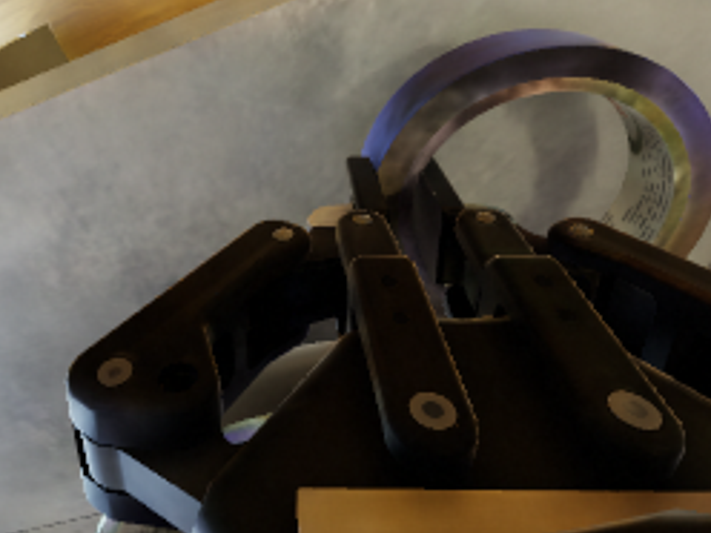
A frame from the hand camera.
Prompt: What's the distance to the point at (173, 356) from the camera position (cm)? A rough figure will do. Just the number.
Response: 9

Prompt: Which is the more faraway one, the point at (227, 287) or the point at (589, 488)?
Response: point at (227, 287)

Prompt: what is the distance from camera to the point at (141, 265) minus the distance to the point at (187, 322)
I need it in cm. A rough figure will do. Just the number.
Response: 13

Prompt: How far is the point at (207, 204) from me, looking through this camera (cm)? A rough figure will do. Just the number.
Response: 21

